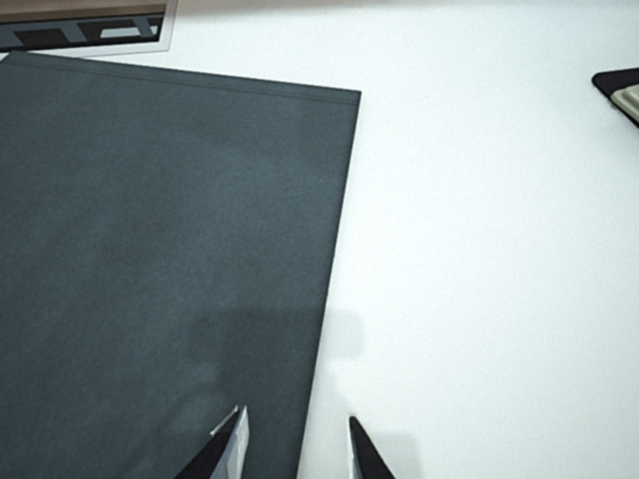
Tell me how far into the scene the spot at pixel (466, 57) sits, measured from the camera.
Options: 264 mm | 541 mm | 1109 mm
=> 264 mm
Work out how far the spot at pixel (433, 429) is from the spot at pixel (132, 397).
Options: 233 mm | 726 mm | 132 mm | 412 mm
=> 132 mm
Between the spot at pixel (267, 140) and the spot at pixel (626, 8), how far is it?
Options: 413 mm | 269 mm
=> 413 mm
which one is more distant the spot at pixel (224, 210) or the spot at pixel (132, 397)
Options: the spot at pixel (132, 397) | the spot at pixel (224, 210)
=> the spot at pixel (224, 210)
